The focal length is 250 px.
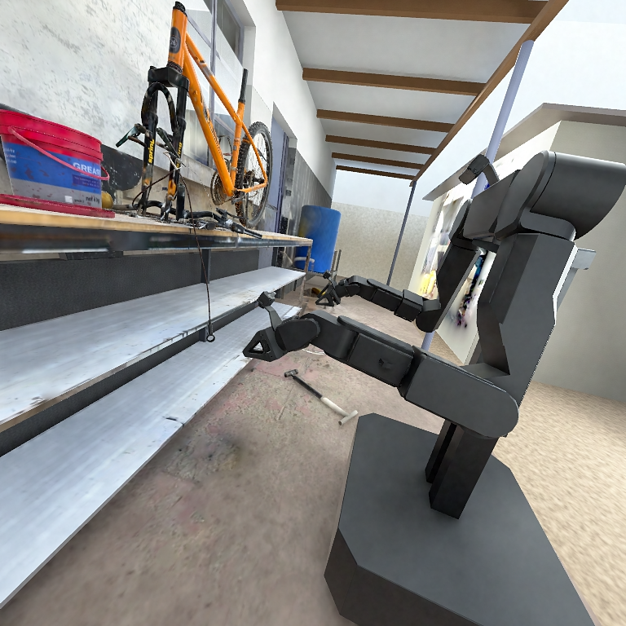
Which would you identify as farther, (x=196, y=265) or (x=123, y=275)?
(x=196, y=265)

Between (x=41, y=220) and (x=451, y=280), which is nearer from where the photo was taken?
(x=41, y=220)

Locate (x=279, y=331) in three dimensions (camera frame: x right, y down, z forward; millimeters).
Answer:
(-65, 36, 485)

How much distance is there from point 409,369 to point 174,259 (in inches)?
58.51

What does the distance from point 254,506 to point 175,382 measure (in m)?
0.718

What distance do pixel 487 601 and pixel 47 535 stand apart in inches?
43.25

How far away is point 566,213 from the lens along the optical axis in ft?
1.222

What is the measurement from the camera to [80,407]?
1.087 metres

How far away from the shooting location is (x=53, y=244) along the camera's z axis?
46.8 centimetres

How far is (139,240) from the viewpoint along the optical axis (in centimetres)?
64.6

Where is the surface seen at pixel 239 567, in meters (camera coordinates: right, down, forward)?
(-0.224, 0.772, 0.750)

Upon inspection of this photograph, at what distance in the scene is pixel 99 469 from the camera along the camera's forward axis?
2.674 ft

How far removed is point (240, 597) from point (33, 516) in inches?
23.80

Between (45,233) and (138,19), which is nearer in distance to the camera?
(45,233)

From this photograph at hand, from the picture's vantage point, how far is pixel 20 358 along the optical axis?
0.630 m

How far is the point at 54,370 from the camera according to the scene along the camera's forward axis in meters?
0.609

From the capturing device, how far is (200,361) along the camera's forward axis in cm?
151.8
